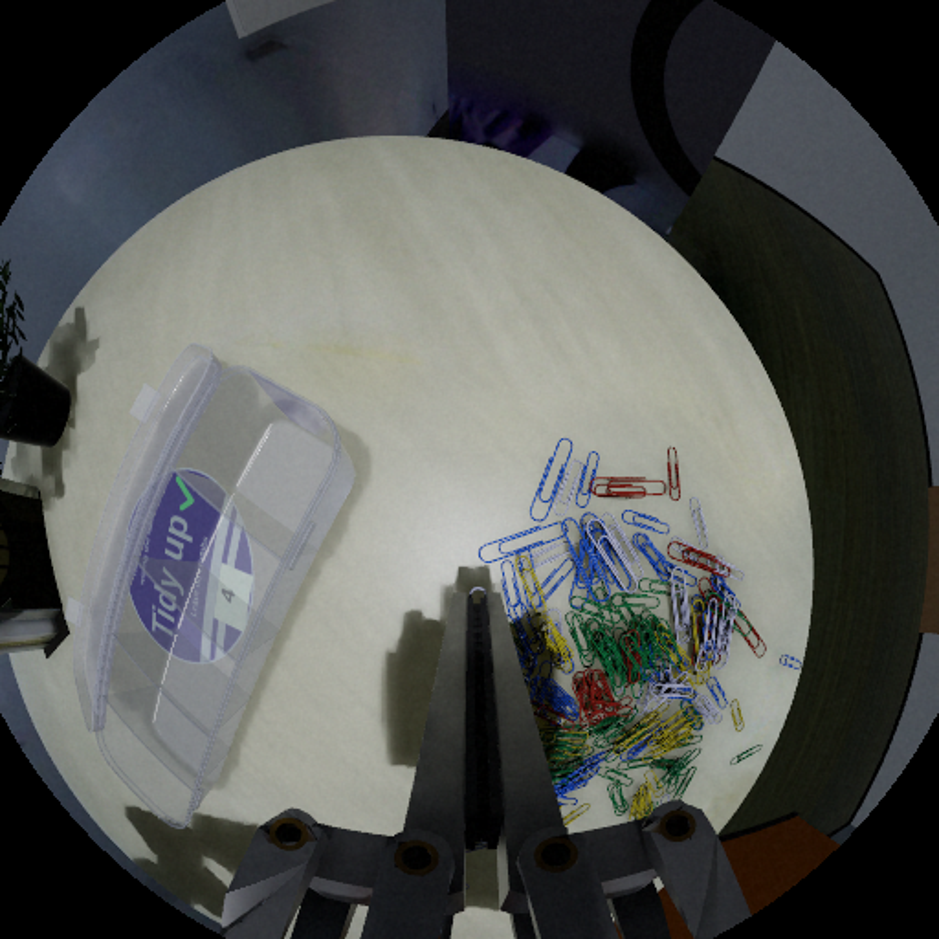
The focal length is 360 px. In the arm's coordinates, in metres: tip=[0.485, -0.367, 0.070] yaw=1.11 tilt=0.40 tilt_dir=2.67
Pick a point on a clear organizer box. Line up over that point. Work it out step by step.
Clear organizer box: pixel (204, 617)
Where the gripper would land: (473, 594)
Gap right in the image ≈ -0.127 m
Gap up in the image ≈ -0.016 m
Image right, in the arm's axes = (cos(yaw), sin(yaw)) = (cos(1.11), sin(1.11)) = (0.445, 0.896)
Image up, in the arm's axes = (-sin(yaw), cos(yaw)) = (-0.896, 0.445)
Move = gap right × image right + gap up × image up = -0.127 × (0.445, 0.896) + (-0.016) × (-0.896, 0.445) = (-0.042, -0.121) m
New position = tip + move = (0.485, -0.367) + (-0.042, -0.121) = (0.443, -0.488) m
Distance to move = √((-0.042)² + (-0.121)²) = 0.128 m
Lined up before moving (within 0.02 m)? 0.128 ≥ 0.02, so no
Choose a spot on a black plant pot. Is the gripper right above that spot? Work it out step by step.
Black plant pot: pixel (65, 400)
Where the gripper would land: (473, 594)
Gap right in the image ≈ -0.397 m
Gap up in the image ≈ 0.130 m
Image right, in the arm's axes = (cos(yaw), sin(yaw)) = (cos(1.11), sin(1.11)) = (0.445, 0.896)
Image up, in the arm's axes = (-sin(yaw), cos(yaw)) = (-0.896, 0.445)
Move = gap right × image right + gap up × image up = -0.397 × (0.445, 0.896) + 0.130 × (-0.896, 0.445) = (-0.293, -0.298) m
New position = tip + move = (0.485, -0.367) + (-0.293, -0.298) = (0.192, -0.665) m
Distance to move = √((-0.293)² + (-0.298)²) = 0.418 m
Lined up (within 0.02 m)? 0.418 ≥ 0.02, so no
